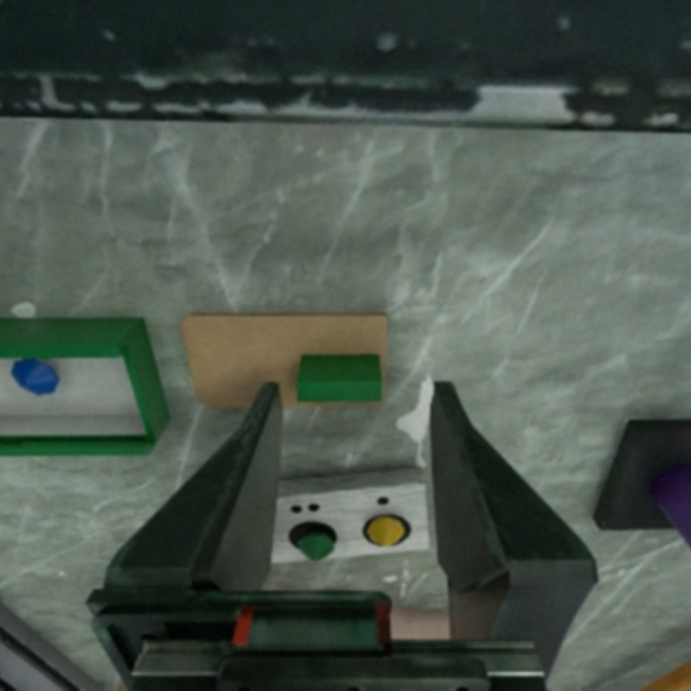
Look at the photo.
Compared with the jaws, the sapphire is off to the left.
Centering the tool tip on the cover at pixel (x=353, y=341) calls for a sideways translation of 0.1 cm to the left.
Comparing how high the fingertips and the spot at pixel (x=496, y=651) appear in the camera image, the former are higher.
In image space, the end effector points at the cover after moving up.
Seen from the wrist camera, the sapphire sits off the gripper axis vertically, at 0.5 cm up.
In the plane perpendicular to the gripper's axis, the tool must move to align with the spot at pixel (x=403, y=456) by 2.4 cm to the right and 5.5 cm down.
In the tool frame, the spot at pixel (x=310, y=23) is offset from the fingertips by 1.4 cm to the left, 12.5 cm up and 3.0 cm forward.
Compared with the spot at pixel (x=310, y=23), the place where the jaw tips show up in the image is lower.
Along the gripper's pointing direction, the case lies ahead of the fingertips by 2.6 cm.
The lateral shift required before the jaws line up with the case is 11.6 cm to the left.
